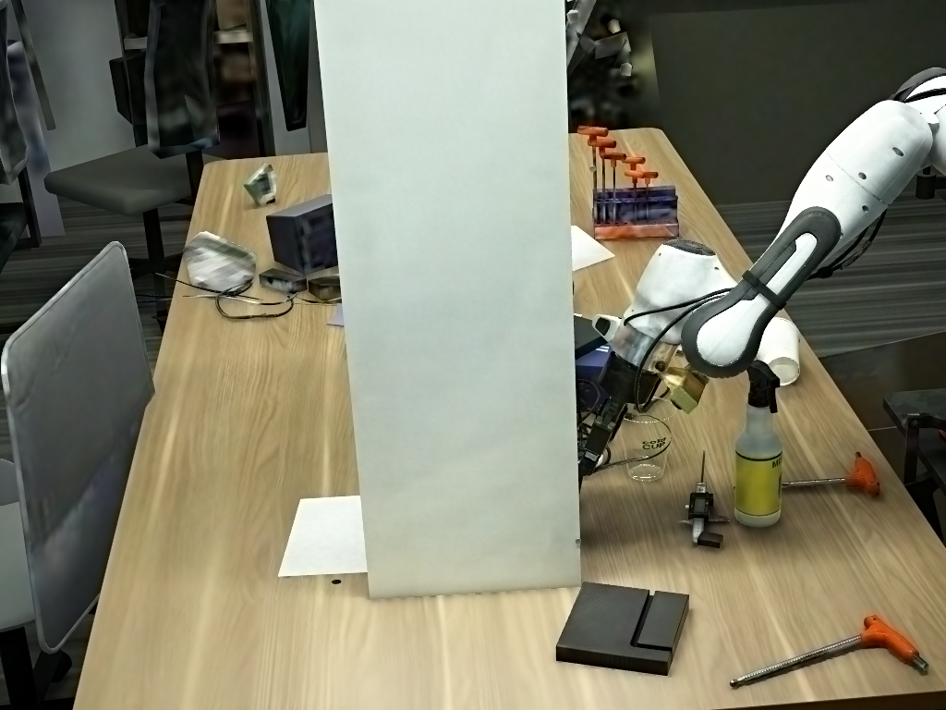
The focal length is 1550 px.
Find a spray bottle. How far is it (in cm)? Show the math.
Location: (760, 473)
Opposite edges: (735, 464), (782, 465)
Size in the image = sqrt((782 - 735)^2 + (465 - 464)^2) = 47 px
Real size: about 6.8 cm
Depth = focal length * real size / size in the image = 1550 * 6.8 / 47 = 224.3 cm
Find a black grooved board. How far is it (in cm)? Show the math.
Location: (607, 618)
Opposite edges: (567, 620), (680, 635)
Size in the image = sqrt((680 - 567)^2 + (635 - 620)^2) = 114 px
Real size: about 15.0 cm
Depth = focal length * real size / size in the image = 1550 * 15.0 / 114 = 203.9 cm
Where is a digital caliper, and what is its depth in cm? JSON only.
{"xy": [701, 496], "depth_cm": 235.7}
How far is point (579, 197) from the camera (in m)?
3.739
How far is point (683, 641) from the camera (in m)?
2.046
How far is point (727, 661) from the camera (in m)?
2.000
